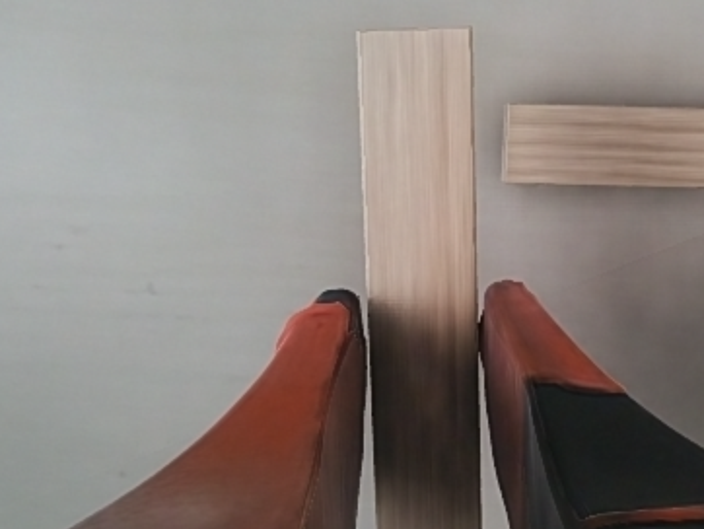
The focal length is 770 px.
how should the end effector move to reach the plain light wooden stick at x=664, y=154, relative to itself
Right: 5.5cm, up: 1.1cm, forward: 5.1cm
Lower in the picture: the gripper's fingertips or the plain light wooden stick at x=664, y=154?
The gripper's fingertips
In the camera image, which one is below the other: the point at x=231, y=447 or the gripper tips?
The point at x=231, y=447
